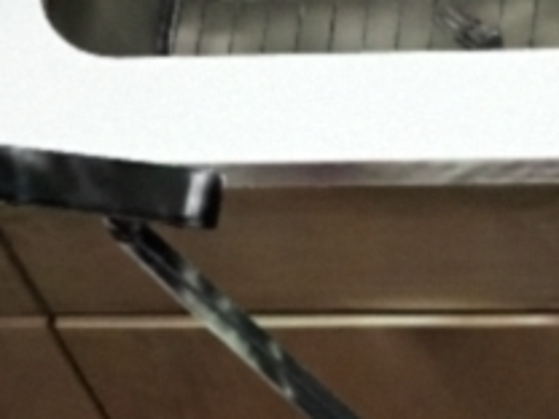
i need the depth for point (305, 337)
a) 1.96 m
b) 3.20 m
b
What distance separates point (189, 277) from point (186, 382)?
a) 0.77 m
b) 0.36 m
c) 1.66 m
a
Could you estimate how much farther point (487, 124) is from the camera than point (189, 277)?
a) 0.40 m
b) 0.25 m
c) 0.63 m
a
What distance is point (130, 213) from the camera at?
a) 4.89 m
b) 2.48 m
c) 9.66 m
b
